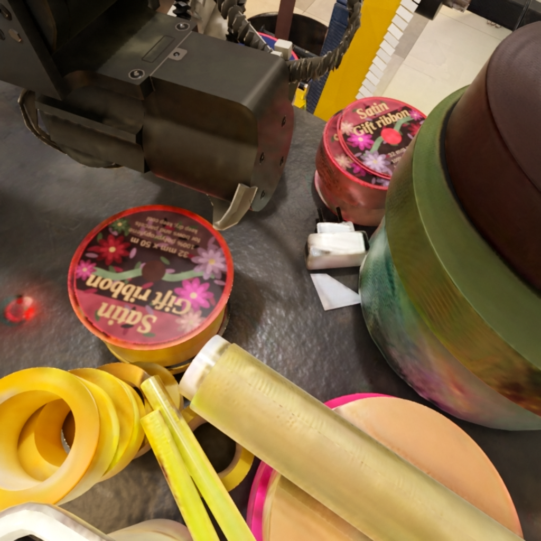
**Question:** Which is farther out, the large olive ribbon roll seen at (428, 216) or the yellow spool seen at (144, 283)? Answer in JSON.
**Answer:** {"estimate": "yellow spool"}

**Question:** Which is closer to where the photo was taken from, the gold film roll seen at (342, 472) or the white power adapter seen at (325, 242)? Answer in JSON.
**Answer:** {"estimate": "gold film roll"}

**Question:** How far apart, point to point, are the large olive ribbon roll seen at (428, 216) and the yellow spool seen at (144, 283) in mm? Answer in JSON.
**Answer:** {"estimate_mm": 165}

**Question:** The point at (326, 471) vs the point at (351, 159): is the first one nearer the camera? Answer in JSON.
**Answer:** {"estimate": true}

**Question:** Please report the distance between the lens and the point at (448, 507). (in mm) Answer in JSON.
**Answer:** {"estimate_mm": 172}

